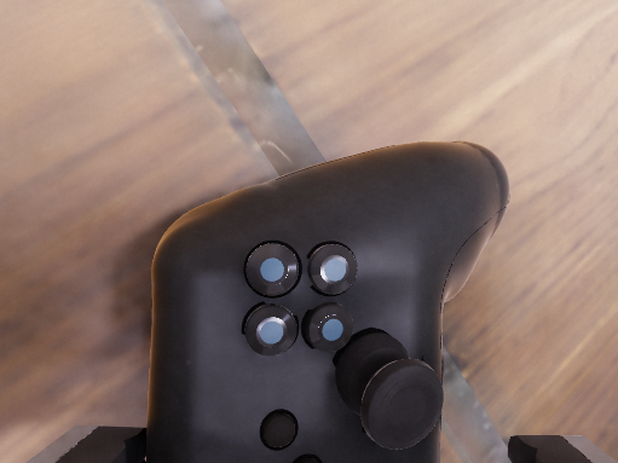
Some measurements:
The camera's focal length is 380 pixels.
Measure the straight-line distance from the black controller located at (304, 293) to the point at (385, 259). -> approx. 1.9 centimetres
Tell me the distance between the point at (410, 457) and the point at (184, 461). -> approx. 4.7 centimetres
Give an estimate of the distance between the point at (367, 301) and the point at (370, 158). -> approx. 3.5 centimetres
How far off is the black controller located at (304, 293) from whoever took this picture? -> approx. 7.7 centimetres
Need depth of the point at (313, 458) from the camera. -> approx. 7.6 centimetres
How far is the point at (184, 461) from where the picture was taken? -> approx. 7.1 centimetres
